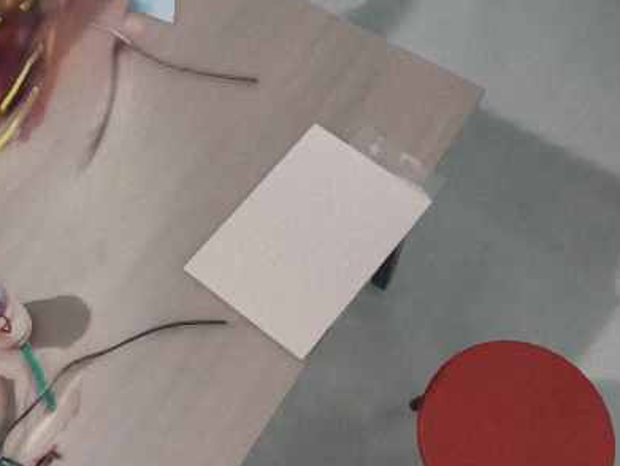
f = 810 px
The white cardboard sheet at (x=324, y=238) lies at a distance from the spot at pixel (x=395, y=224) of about 0.1 m.
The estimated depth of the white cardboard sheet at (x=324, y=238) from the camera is 1.1 m.
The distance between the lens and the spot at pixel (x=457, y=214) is 2.0 m.
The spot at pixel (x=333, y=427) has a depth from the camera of 1.8 m.
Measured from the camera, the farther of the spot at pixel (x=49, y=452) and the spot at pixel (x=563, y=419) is the spot at pixel (x=563, y=419).
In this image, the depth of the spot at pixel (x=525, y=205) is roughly 2.0 m.
